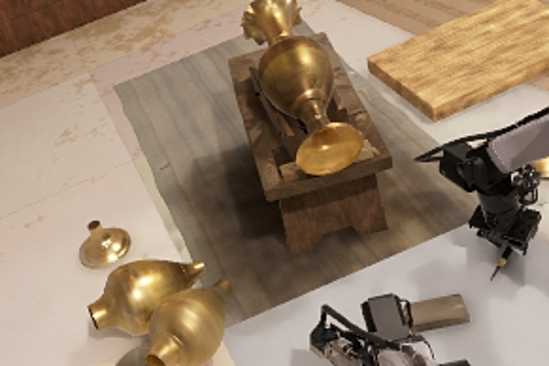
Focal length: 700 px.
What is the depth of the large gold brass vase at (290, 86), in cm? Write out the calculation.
True size ≈ 12.7 cm
Opposite edges: (267, 98), (332, 68)
Size in pixels = √((332 - 267)² + (98 - 68)²) = 72 px
Depth = focal length · true size / size in pixels = 700 · 12.7 / 72 = 123.5 cm
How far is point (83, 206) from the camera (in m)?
1.755
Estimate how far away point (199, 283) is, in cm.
143.4
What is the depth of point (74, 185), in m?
1.839
